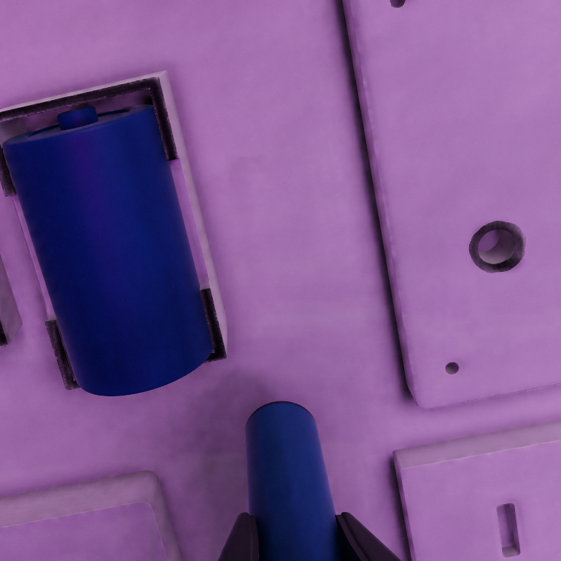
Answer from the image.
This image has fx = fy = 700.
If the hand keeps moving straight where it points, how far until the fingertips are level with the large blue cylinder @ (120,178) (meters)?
0.011 m.
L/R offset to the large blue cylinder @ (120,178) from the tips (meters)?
Left 0.034 m.
